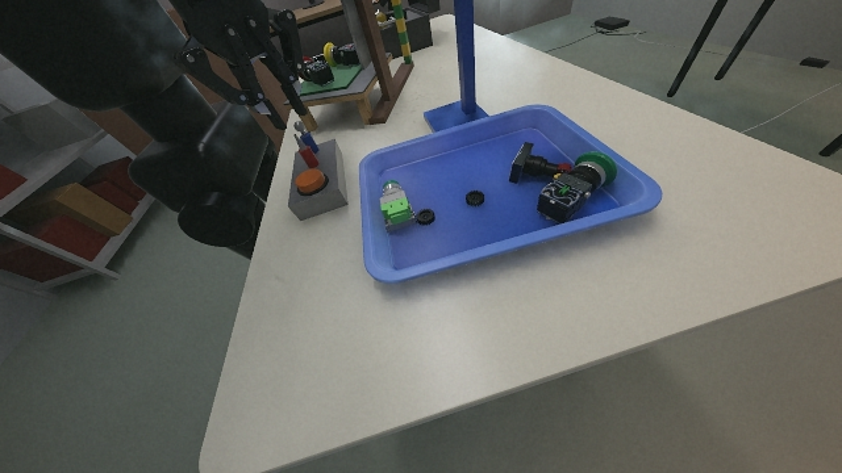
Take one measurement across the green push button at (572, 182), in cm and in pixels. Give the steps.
True size ≈ 3.3 cm
Edge pixels: (564, 173), (586, 199)
Apparent size = sqrt((586 - 564)^2 + (199 - 173)^2) = 34 px
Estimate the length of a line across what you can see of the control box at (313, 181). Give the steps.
True size ≈ 8.1 cm
Edge pixels: (289, 189), (344, 171)
Apparent size = sqrt((344 - 289)^2 + (189 - 171)^2) = 58 px
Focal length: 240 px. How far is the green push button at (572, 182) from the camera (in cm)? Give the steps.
Depth = focal length * true size / apparent size = 240 * 3.3 / 34 = 23.3 cm
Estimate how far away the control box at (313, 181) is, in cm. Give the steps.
Depth = focal length * true size / apparent size = 240 * 8.1 / 58 = 33.5 cm
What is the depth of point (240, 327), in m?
0.25
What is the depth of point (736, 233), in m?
0.21
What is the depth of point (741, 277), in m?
0.19
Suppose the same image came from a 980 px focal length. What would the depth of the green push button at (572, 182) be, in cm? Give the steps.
Depth = focal length * true size / apparent size = 980 * 3.3 / 34 = 95.1 cm
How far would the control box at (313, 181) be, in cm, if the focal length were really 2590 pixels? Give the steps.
Depth = focal length * true size / apparent size = 2590 * 8.1 / 58 = 361.7 cm
